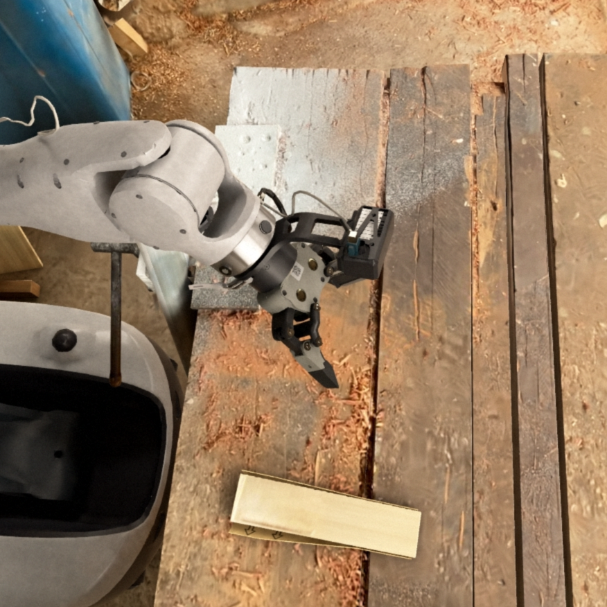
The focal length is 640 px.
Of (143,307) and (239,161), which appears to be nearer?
(239,161)

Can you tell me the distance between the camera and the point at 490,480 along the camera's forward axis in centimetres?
75.9

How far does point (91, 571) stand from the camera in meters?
1.16

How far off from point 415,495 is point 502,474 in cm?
10.6

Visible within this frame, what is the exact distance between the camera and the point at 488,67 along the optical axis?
181.1 centimetres

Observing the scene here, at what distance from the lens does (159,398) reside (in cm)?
128.4

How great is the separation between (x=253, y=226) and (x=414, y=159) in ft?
1.35

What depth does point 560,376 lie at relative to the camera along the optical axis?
782 millimetres

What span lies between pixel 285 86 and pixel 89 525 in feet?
2.95

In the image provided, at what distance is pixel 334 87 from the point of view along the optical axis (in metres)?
0.95

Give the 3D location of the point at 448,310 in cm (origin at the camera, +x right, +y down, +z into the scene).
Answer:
(18.8, 0.8, 82.3)

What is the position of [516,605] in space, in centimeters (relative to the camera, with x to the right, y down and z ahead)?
(24.8, 35.0, 74.9)

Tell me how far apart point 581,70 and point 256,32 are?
4.125ft

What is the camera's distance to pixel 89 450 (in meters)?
1.37

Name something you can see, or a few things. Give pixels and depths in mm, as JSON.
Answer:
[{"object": "small wooden block", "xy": [131, 46], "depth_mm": 1868}]

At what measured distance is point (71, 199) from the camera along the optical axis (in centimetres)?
56.2

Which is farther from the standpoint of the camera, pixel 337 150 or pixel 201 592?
pixel 337 150

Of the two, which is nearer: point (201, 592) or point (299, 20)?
point (201, 592)
